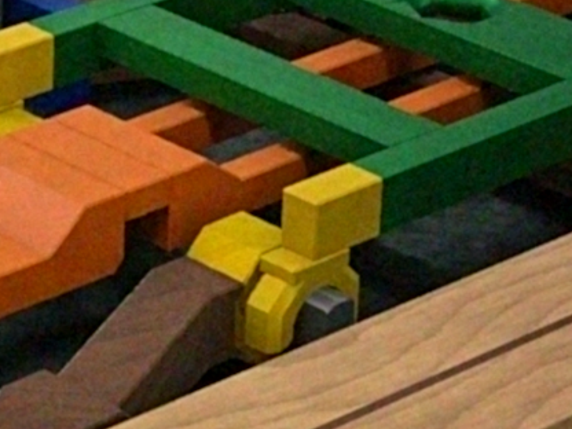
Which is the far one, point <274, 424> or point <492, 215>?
point <492, 215>

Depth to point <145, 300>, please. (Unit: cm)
46.1

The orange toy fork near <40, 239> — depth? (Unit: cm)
46.4

